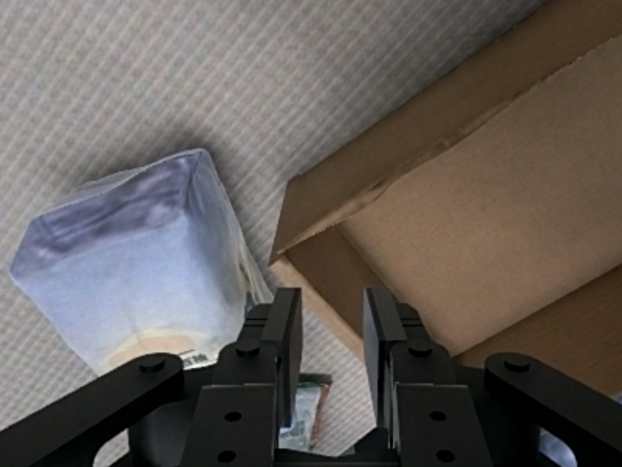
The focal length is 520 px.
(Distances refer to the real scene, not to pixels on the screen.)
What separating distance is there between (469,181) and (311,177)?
0.408 feet

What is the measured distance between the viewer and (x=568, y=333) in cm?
43.9

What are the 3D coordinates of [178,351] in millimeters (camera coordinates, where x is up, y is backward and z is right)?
(-72, -327, -80)

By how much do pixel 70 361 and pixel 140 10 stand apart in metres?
0.305

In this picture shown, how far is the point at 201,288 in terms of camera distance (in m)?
0.308

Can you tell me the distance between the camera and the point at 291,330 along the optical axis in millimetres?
123

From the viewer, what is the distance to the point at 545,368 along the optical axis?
0.102 metres

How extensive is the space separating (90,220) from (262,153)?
123mm

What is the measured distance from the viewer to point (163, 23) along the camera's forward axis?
31.5 cm

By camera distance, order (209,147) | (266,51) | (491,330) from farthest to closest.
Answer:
(491,330) → (209,147) → (266,51)

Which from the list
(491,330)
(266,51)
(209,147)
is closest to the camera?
(266,51)

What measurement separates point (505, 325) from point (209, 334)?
0.287 m

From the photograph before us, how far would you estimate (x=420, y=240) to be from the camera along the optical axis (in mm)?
416

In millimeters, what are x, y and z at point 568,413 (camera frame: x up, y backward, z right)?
(-30, -88, 44)

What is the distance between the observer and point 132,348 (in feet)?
1.051

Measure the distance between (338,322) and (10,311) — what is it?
0.277 m

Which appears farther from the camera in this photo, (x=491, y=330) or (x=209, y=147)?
(x=491, y=330)

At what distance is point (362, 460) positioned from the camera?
8.1 cm

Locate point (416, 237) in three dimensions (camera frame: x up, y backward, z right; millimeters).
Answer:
(-2, -415, 86)

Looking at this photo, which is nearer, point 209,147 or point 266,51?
point 266,51

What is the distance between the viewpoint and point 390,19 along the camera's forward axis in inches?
12.71

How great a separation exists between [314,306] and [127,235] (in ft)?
0.370
